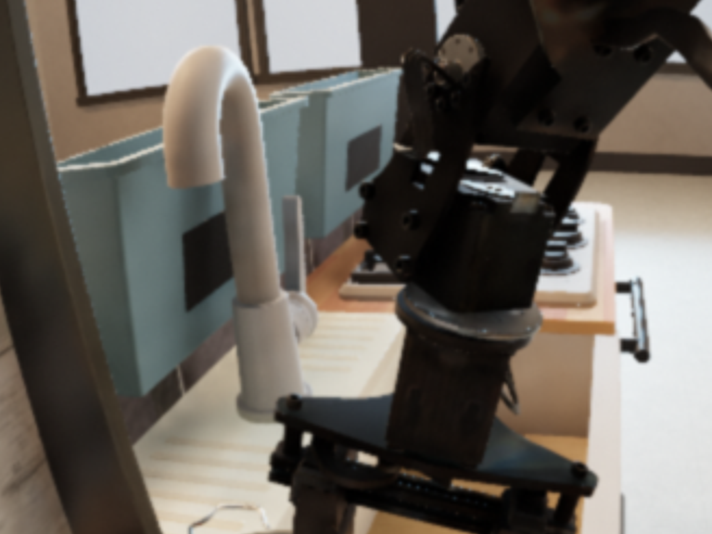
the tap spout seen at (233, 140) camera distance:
42 centimetres
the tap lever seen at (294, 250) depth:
50 centimetres
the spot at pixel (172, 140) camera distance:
34 centimetres
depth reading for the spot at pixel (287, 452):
23 centimetres
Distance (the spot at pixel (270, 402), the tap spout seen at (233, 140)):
16 centimetres
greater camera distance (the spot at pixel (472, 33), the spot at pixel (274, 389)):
The spot at pixel (274, 389)
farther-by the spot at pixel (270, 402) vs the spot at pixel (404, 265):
26 centimetres
